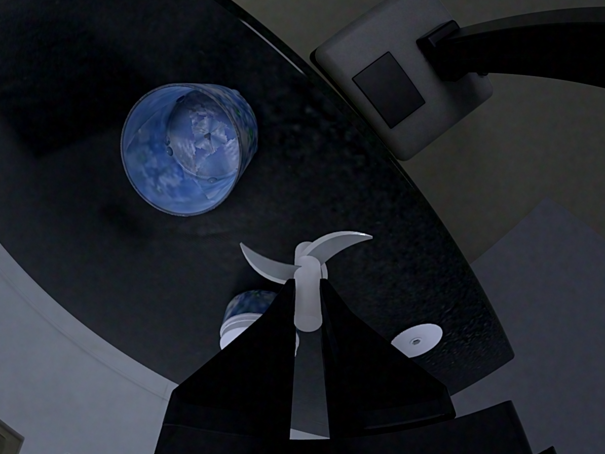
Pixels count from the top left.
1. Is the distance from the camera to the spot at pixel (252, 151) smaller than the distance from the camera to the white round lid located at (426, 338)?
Yes.
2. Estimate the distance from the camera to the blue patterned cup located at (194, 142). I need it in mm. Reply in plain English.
Relative to the camera, the blue patterned cup located at (194, 142) sits at a depth of 210 mm.
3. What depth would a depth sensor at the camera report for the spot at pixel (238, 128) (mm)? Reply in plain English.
The spot at pixel (238, 128) appears at a camera distance of 143 mm.
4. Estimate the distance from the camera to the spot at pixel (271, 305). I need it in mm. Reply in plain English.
The range from the camera to the spot at pixel (271, 305) is 84 mm.
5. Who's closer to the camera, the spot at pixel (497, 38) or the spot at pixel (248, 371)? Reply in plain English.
Depth-wise, of the spot at pixel (497, 38) and the spot at pixel (248, 371), the nearer is the spot at pixel (248, 371).
